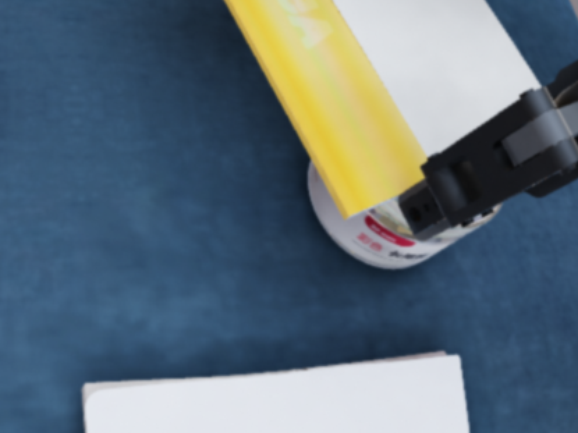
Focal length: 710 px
**Which sits in front relative to the camera, the point at (82,198) or the point at (514,223)?**
The point at (82,198)

**Identify the one closer to the camera: the point at (513,242) or the point at (156,390).**
The point at (156,390)

**Compare the point at (465,212) with the point at (96,404): which one is closer to the camera?**
The point at (465,212)

**How much distance separates the camera from the point at (566,422)? Round it.**
43cm

**distance from the point at (96,404) to the point at (82,198)? Round it.**
11cm

**how far is the point at (465,212) from the point at (513,242) in real life
Round it.**
27cm

